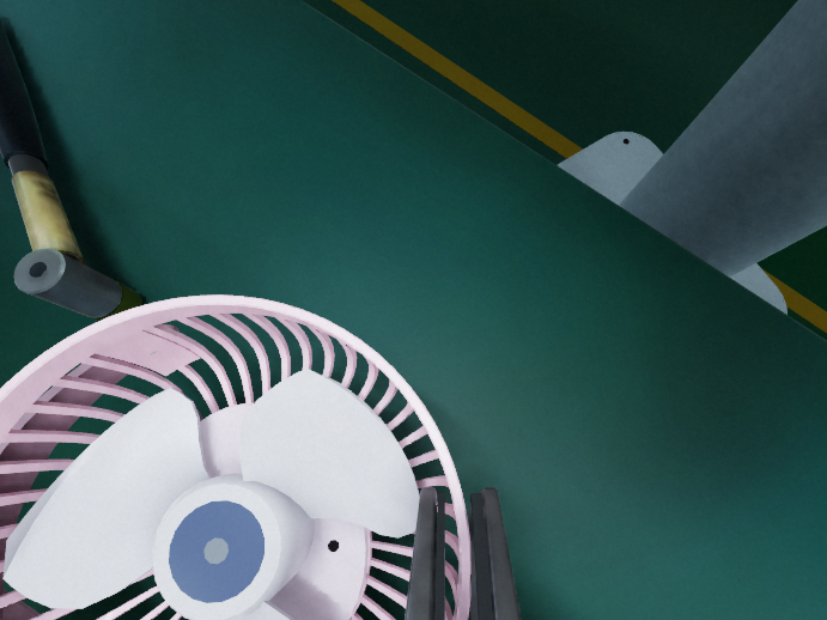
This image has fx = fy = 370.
(1) Is the small hammer at x=48, y=224 less than 40cm from the gripper's fingertips?
Solution: Yes.
